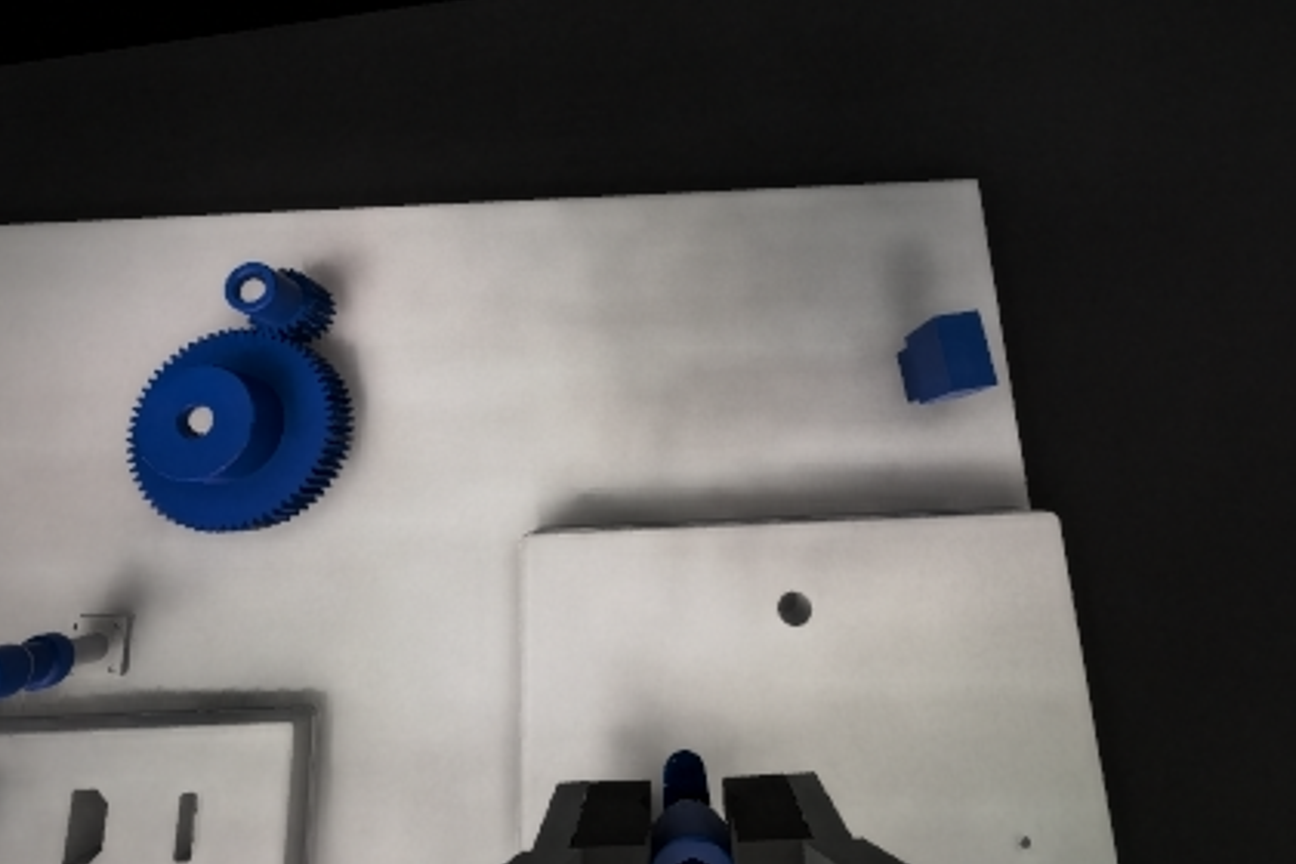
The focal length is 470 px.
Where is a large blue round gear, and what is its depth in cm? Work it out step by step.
Pixel: (257, 378)
Opposite edges: (136, 398), (341, 466)
Span in the image = √((341 - 136)² + (466 - 398)²) = 216 px
Real span ≈ 6.4 cm
Depth = focal length · real span / span in the image = 470 · 6.4 / 216 = 13.9 cm
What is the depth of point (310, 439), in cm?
13.9
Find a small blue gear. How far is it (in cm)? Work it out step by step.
Pixel: (303, 313)
Opposite edges: (271, 329), (287, 271)
Span in the image = √((287 - 271)² + (329 - 271)²) = 60 px
Real span ≈ 1.8 cm
Depth = focal length · real span / span in the image = 470 · 1.8 / 60 = 14.1 cm
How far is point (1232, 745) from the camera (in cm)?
13.8
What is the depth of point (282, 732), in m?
0.129
